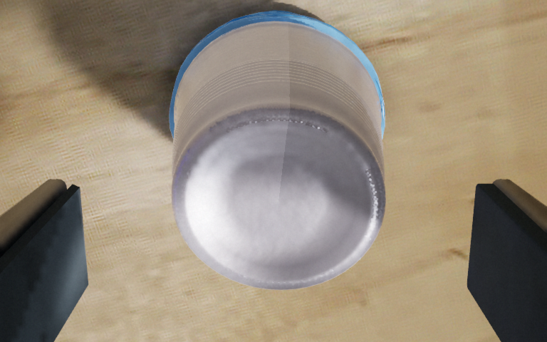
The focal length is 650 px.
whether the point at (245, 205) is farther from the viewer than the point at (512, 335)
Yes.
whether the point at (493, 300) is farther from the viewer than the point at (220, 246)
No.
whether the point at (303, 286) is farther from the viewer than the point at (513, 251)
Yes.
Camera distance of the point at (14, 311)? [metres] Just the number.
0.091
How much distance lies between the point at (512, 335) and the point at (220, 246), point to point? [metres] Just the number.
0.063
